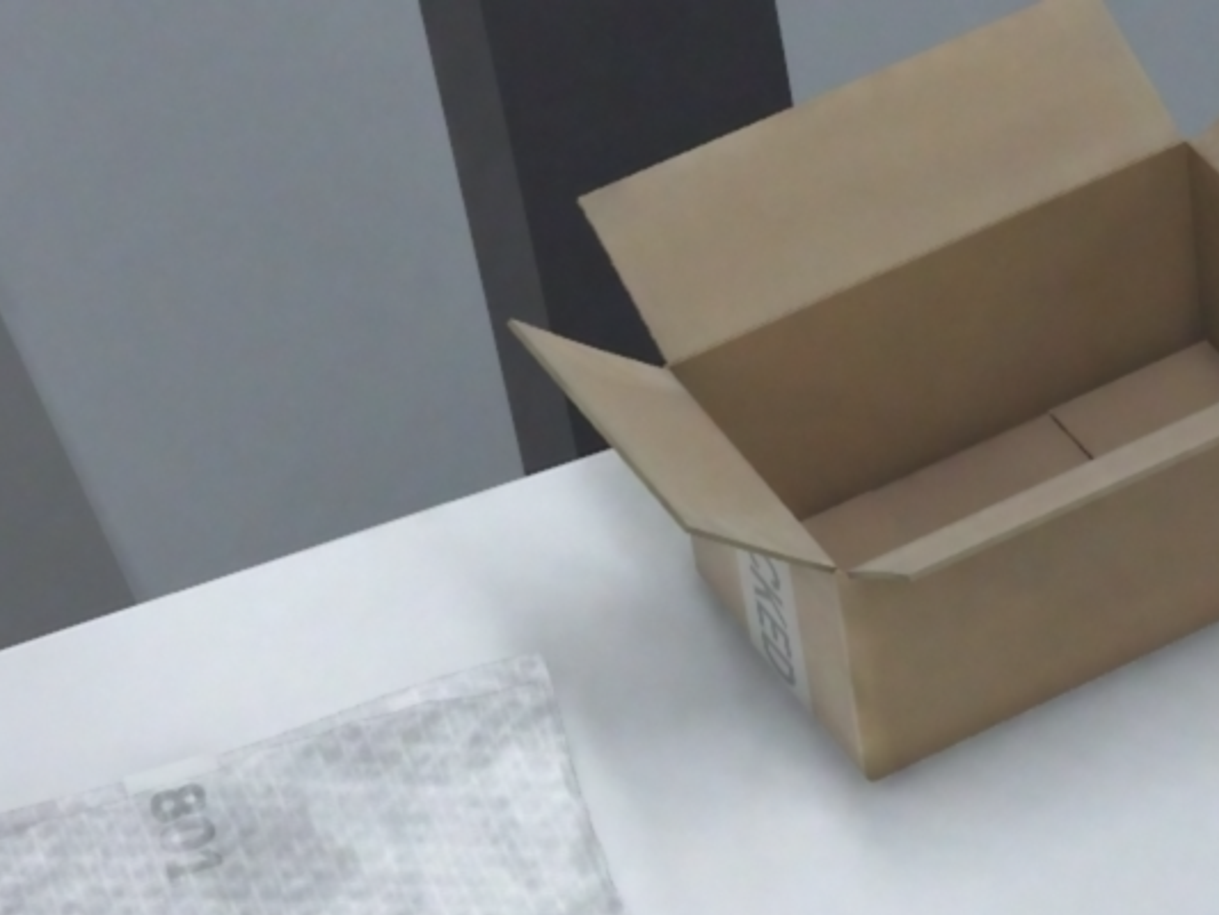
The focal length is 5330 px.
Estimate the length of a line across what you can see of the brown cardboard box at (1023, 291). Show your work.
True size ≈ 24.4 cm
Edge pixels: (913, 55), (1185, 638)
Apparent size = √((1185 − 913)² + (638 − 55)²) = 643 px
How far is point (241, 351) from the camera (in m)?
3.378
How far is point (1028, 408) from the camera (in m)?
2.023
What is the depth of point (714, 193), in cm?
195.0
